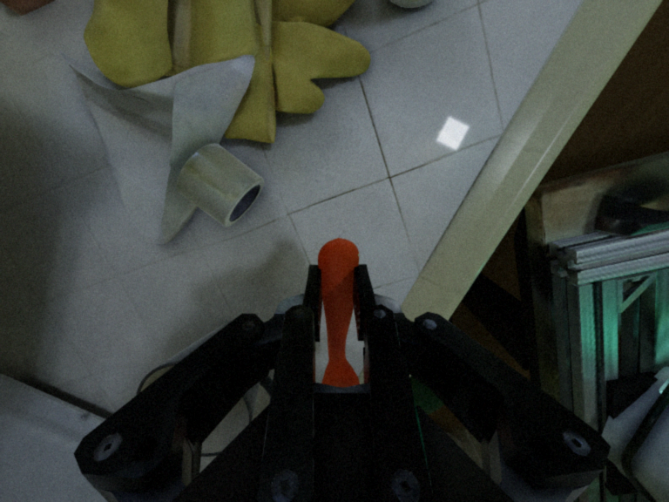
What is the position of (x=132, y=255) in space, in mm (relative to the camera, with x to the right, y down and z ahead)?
(-227, 5, 296)

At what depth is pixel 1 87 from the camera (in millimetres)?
258

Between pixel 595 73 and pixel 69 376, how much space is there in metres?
0.66

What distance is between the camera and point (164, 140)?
257 mm

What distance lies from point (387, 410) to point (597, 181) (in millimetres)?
358

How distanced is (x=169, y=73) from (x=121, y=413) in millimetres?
271

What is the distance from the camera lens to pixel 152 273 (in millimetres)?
301

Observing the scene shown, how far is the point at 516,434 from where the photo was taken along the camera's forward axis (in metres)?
0.07

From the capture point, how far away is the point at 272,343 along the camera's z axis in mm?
102

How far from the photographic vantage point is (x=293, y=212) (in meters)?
0.28

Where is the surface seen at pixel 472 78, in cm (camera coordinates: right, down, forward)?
(12.4, -15.5, 23.6)

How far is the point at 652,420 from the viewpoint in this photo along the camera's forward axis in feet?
0.88

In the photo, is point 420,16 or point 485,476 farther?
point 420,16

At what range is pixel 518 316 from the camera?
0.51 m

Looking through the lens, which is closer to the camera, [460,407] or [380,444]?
[380,444]

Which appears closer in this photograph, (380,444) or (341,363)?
(380,444)

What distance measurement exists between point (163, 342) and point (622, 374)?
0.58m
